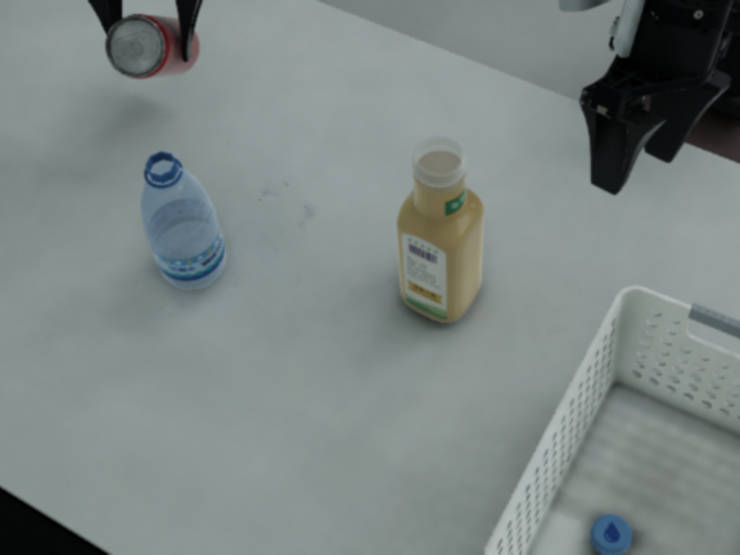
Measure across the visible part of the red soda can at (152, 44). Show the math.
True size ≈ 5.5 cm
Endpoints: (152, 15), (152, 78)
Apparent size = 78 - 15 = 63 px
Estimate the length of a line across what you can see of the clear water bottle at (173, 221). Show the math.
True size ≈ 6.3 cm
Endpoints: (145, 231), (214, 208)
Apparent size = √((214 - 145)² + (231 - 208)²) = 73 px
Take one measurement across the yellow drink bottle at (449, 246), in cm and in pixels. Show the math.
True size ≈ 7.3 cm
Endpoints: (398, 246), (483, 246)
Apparent size = 483 - 398 = 85 px
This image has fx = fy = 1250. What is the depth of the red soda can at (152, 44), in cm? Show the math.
Depth = focal length × true size / apparent size = 1250 × 5.5 / 63 = 109.1 cm
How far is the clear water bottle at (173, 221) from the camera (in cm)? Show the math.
Depth = focal length × true size / apparent size = 1250 × 6.3 / 73 = 107.9 cm
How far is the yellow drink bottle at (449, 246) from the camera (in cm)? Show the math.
Depth = focal length × true size / apparent size = 1250 × 7.3 / 85 = 107.4 cm
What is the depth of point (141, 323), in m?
1.139
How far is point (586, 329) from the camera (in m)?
1.084
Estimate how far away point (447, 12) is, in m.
1.344
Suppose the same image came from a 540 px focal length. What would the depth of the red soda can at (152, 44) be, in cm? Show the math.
Depth = focal length × true size / apparent size = 540 × 5.5 / 63 = 47.1 cm
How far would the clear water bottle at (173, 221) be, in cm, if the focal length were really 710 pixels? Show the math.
Depth = focal length × true size / apparent size = 710 × 6.3 / 73 = 61.3 cm
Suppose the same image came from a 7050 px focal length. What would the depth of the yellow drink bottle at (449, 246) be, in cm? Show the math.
Depth = focal length × true size / apparent size = 7050 × 7.3 / 85 = 605.5 cm
